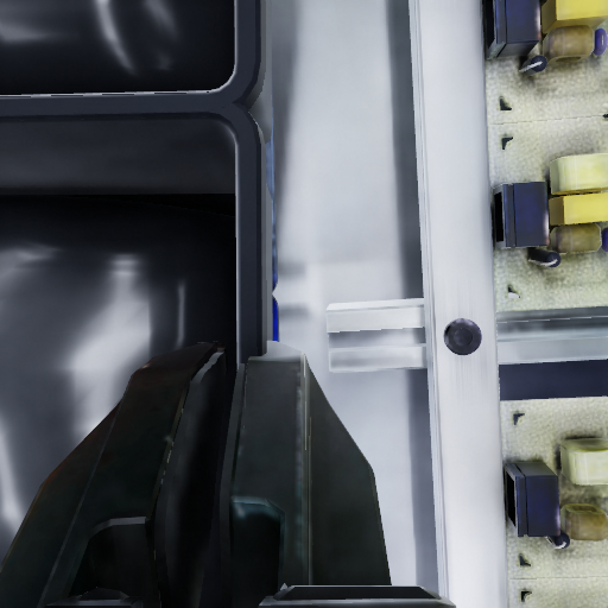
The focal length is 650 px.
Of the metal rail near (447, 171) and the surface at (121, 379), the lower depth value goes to the surface at (121, 379).
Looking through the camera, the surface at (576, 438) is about 23.0 cm away.
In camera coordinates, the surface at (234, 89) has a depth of 8.4 cm.
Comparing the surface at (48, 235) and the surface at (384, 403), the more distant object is the surface at (384, 403).
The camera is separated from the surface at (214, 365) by 9.5 cm.
